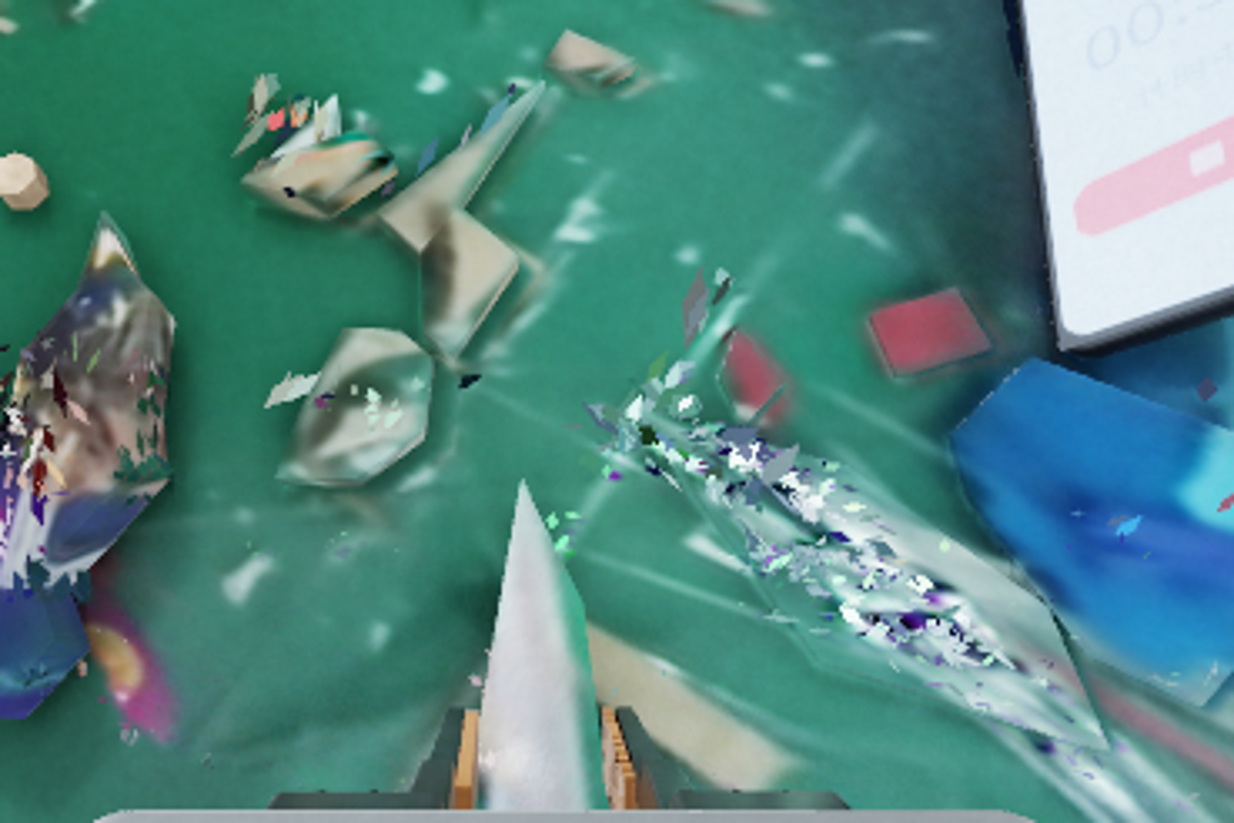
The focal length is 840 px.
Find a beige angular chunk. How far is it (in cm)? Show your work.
Location: (302, 189)
Endpoints: (281, 206), (367, 134)
Size in the image = √((367 - 281)² + (206 - 134)²) = 112 px
Actual size ≈ 3.4 cm
Distance from the camera = focal length × actual size / size in the image = 840 × 3.4 / 112 = 25.5 cm
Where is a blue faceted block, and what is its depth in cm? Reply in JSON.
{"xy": [1148, 526], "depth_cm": 22.9}
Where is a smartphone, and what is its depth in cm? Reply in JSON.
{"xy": [1185, 145], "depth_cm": 22.5}
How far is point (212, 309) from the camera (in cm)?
25.1
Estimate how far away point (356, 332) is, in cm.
24.1
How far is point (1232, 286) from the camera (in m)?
0.209
